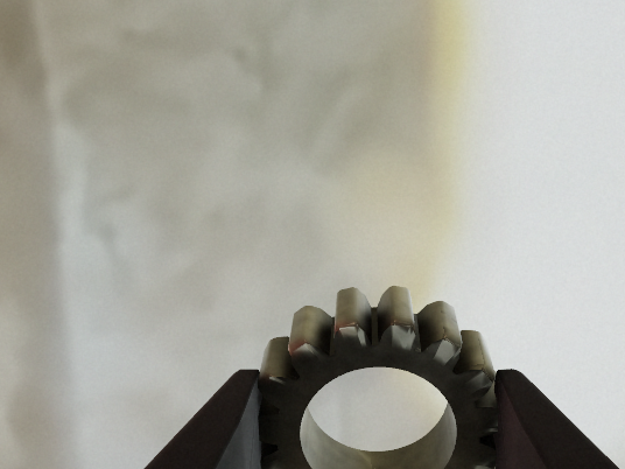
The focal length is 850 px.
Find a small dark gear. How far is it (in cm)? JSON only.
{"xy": [447, 464], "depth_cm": 11.1}
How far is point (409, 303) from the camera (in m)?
0.109
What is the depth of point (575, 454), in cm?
8.4
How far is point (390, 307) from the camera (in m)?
0.107
